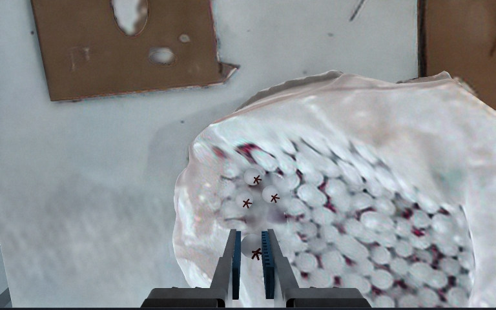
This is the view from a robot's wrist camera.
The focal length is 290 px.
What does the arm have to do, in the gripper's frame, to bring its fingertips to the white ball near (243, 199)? 6 mm left, then 13 mm up, then 53 mm forward
